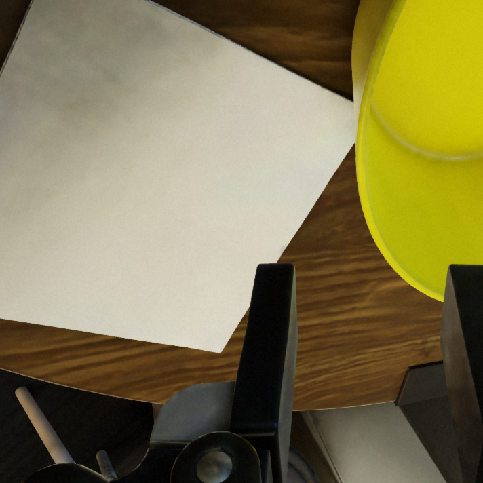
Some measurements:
Distance from the fingertips to the surface at (291, 131): 4.6 inches.
The white napkin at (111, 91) is positioned to the gripper's left.
From the fingertips, the distance to the surface at (22, 169) comes to 5.1 inches.
